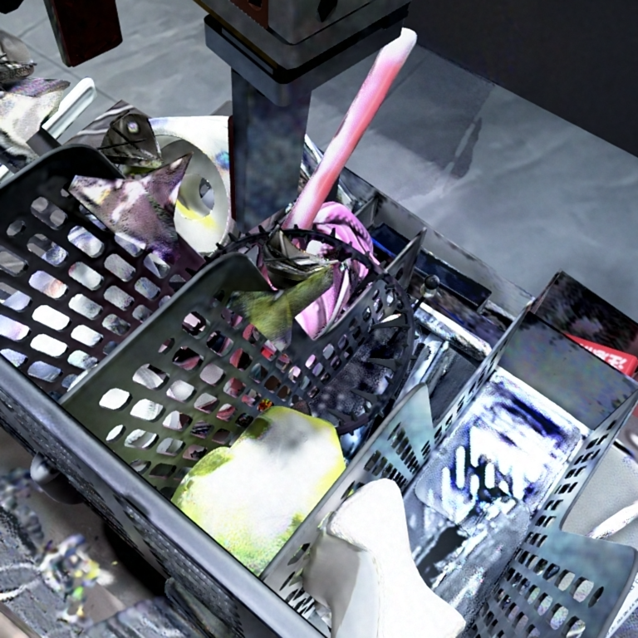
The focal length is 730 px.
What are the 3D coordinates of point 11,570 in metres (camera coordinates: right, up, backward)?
(-0.185, -0.151, -0.437)

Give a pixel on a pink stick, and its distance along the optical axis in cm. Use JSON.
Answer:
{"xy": [390, 66], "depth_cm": 45.4}

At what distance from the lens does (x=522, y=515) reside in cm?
45.5

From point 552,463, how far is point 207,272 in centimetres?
32.7

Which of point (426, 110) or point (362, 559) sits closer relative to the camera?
point (362, 559)

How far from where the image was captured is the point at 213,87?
170.1 cm

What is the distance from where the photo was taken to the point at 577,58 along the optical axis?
1.580 m

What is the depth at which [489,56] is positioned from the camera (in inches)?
67.40

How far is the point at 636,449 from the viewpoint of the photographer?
0.500 m

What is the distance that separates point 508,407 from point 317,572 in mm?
272

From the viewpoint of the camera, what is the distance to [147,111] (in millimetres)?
1652

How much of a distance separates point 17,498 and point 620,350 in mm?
407

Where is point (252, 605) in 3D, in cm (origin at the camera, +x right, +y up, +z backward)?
(-1.8, -7.5, -19.1)

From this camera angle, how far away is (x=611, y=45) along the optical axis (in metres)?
1.511

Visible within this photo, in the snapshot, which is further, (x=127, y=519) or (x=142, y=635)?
(x=142, y=635)

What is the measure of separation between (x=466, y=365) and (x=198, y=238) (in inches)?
7.53

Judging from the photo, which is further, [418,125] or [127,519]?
[418,125]

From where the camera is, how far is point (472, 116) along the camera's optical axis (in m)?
1.705

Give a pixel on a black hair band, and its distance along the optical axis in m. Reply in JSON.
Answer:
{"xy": [401, 362], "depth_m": 0.423}
